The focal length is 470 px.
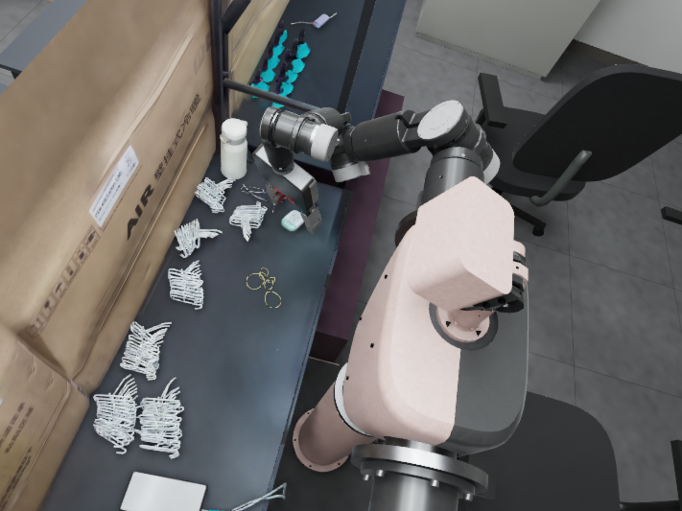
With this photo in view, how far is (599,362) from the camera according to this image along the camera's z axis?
2.100 meters

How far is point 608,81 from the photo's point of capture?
4.329ft

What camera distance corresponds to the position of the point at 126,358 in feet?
3.185

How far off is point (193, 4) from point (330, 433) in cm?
93.5

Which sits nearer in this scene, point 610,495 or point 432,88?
point 610,495

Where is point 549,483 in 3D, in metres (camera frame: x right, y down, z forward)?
(0.592, 0.648, 1.310)

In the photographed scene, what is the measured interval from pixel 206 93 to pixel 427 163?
62.72 inches

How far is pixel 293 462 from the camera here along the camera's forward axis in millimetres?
1418

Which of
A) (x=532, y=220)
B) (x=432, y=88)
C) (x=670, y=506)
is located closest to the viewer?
(x=670, y=506)

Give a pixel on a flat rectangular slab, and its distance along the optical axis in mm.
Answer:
(164, 503), 880 mm

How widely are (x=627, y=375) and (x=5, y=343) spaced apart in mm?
2331

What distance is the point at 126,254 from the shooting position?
35.03 inches

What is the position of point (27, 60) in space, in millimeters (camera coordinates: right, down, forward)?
(-882, -548, 1334)

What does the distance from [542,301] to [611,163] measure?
75.1 centimetres

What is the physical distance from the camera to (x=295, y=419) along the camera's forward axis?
148.0cm

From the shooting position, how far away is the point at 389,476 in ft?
1.754

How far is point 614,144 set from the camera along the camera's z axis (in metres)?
1.591

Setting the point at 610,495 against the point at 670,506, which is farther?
the point at 610,495
